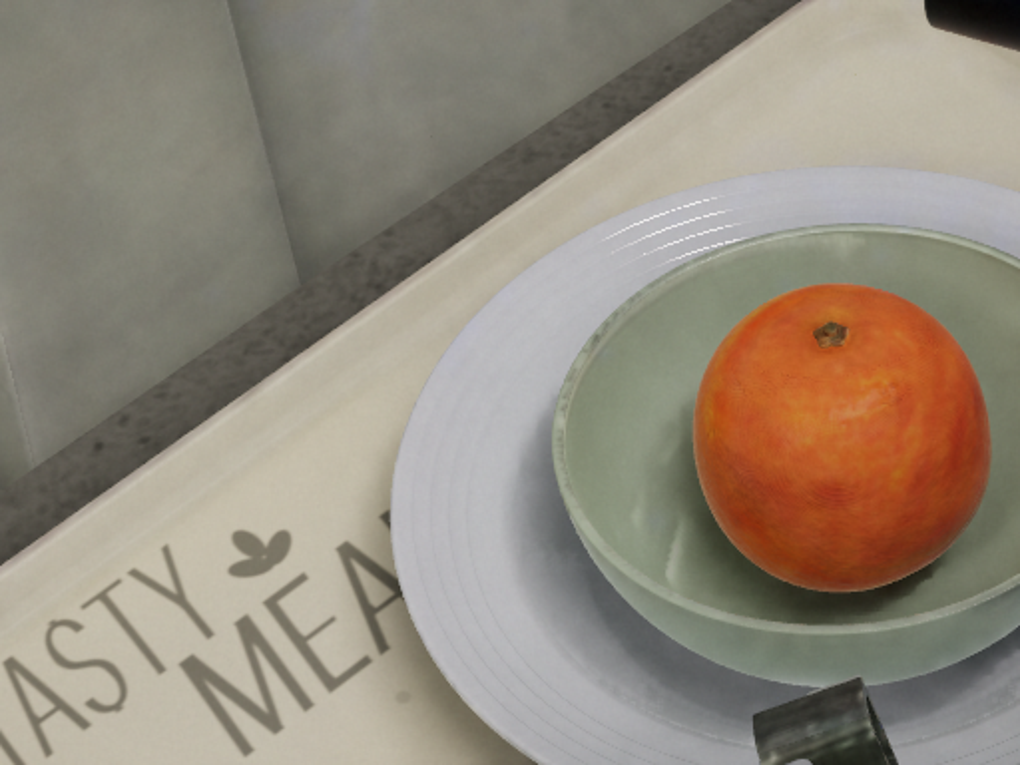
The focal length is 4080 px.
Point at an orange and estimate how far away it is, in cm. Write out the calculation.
Position in the image: (861, 389)
Opposite edges: (842, 282), (842, 591)
Size in pixels = 591 − 282 = 309 px
Actual size ≈ 7.8 cm
Depth = focal length × actual size / size in pixels = 4080 × 7.8 / 309 = 103.0 cm
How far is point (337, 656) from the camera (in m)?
1.067
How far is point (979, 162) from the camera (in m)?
1.163
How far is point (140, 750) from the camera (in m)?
1.053
